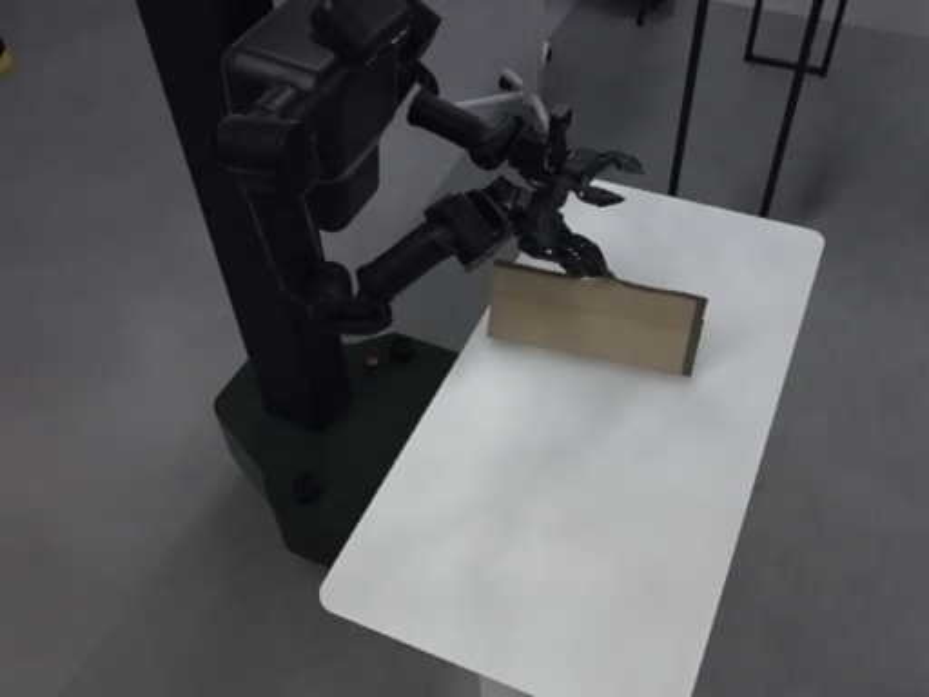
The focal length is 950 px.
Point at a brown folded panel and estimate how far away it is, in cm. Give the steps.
Position in the image: (554, 311)
Edges: (491, 292), (700, 333)
Apparent size = √((700 − 491)² + (333 − 292)²) = 213 px
Physical size ≈ 39.8 cm
Depth = focal length × physical size / apparent size = 950 × 39.8 / 213 = 177.5 cm
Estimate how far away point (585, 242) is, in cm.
171.4
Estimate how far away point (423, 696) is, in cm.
220.3
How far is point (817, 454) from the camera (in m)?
2.626
